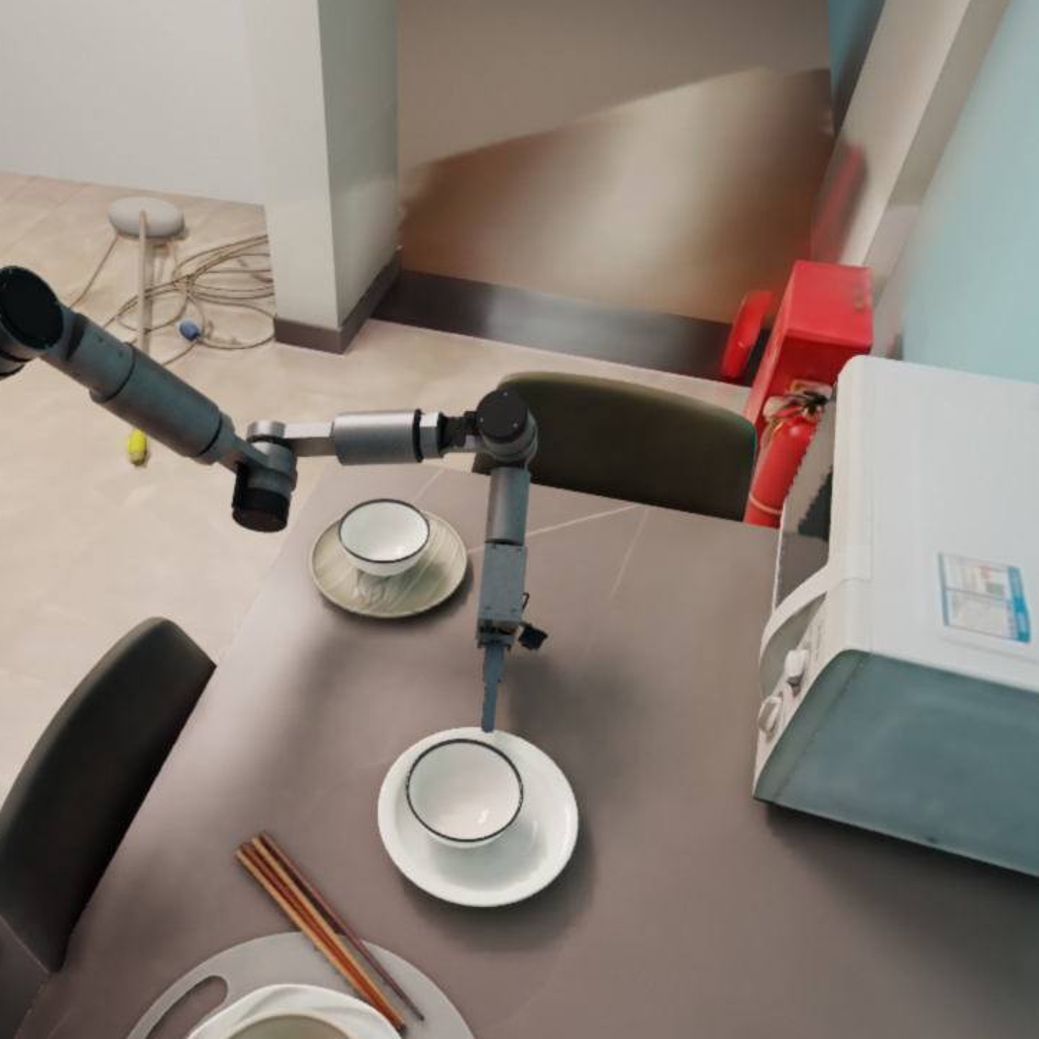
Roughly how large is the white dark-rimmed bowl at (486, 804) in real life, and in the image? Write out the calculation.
Physical span ≈ 11.6 cm
Edge pixels: (423, 751), (504, 831)
Span in pixels = √((504 − 423)² + (831 − 751)²) = 114 px
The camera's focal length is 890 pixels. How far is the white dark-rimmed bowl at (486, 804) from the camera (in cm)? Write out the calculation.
Distance = focal length × physical span / span in pixels = 890 × 11.6 / 114 = 90.6 cm
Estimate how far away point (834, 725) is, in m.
0.79
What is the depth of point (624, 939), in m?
0.84
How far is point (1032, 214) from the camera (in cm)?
148.0
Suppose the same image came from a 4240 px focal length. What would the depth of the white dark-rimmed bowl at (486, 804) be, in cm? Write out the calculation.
Distance = focal length × physical span / span in pixels = 4240 × 11.6 / 114 = 431.4 cm
